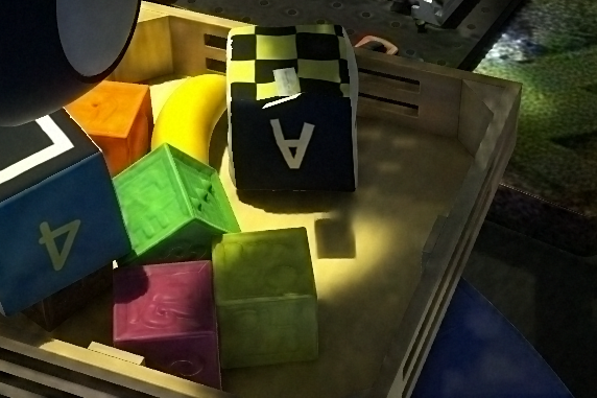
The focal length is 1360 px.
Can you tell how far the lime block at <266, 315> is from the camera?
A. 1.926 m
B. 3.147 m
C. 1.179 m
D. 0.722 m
D

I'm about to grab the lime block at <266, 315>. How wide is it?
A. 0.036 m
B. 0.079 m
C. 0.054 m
C

